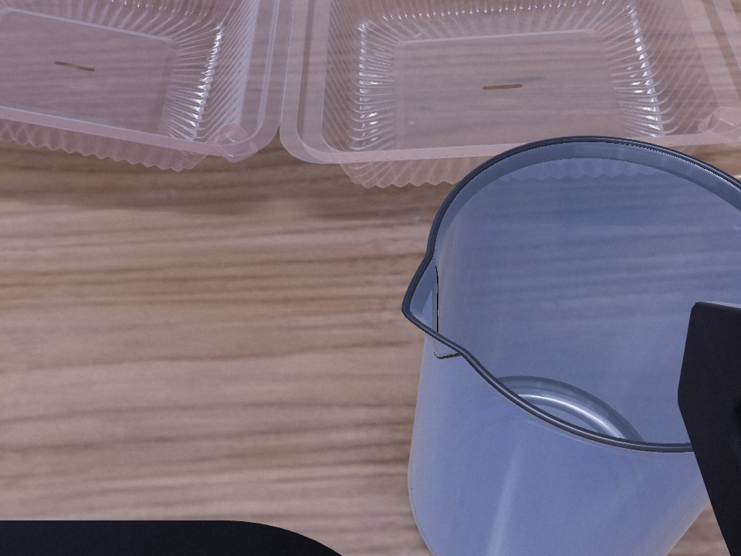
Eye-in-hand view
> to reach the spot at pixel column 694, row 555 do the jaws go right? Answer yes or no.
yes
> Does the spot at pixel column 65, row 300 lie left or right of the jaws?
left
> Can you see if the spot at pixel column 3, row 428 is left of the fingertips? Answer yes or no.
yes
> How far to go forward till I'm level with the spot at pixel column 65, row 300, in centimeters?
roughly 15.1 cm
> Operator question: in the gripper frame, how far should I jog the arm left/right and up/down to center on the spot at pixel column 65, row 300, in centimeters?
8.5 cm to the left, 6.4 cm down
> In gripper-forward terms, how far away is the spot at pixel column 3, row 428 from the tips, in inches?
roughly 4.4 in
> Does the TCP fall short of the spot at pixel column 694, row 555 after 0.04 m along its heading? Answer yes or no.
yes
